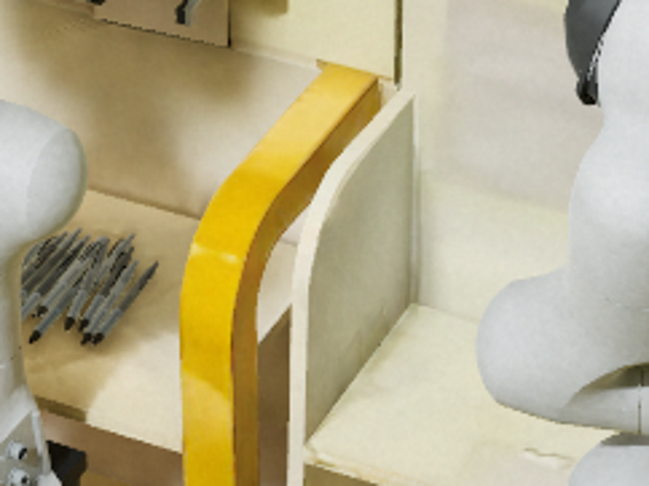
Measured from the camera, point column 615, row 79 is 2.0 m away.
Measured from the camera, point column 9, row 339 is 2.5 m away.
The estimated depth of point column 631, row 256 from the camera is 2.0 m.
Seen from the camera, point column 583, row 22 lies at a depth of 2.0 m.
From the viewpoint of this photo, point column 610, row 106 is 2.0 m away.
Along the camera's viewing axis, point column 620, row 476 is 2.2 m out.
